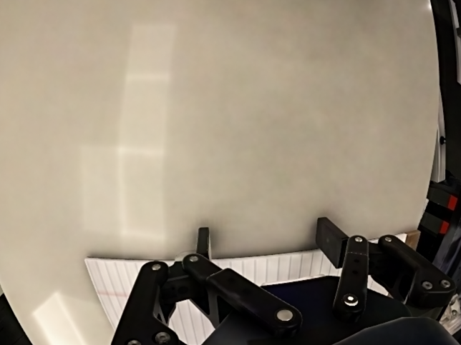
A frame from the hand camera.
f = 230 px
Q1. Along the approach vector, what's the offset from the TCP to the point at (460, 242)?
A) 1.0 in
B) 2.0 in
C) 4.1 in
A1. A)

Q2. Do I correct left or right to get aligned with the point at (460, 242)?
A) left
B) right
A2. B)

